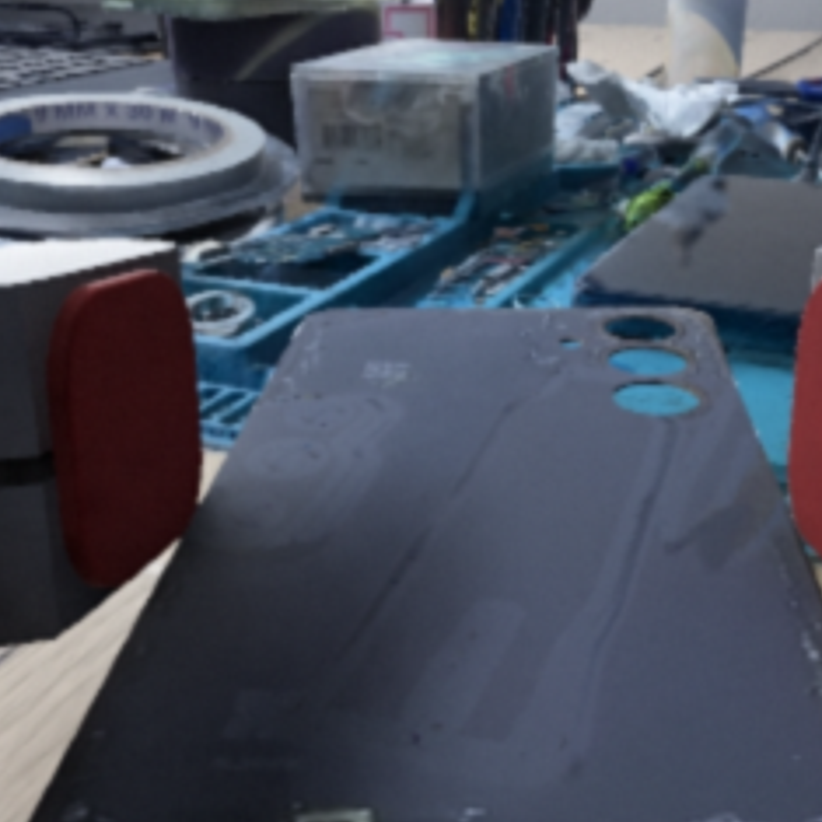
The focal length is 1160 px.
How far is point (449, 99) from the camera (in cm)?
35.1
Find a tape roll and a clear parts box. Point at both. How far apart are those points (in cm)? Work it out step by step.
Tape roll: pixel (96, 190), depth ≈ 33.5 cm
Clear parts box: pixel (442, 148), depth ≈ 35.8 cm
Offset across the image ≈ 10.1 cm
Depth offset = 35.8 − 33.5 = 2.3 cm
Total distance = √(offset across the image² + depth offset²) = √(10.1² + 2.3²) = 10.4 cm
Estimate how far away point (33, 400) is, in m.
0.105
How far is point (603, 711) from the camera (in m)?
0.110
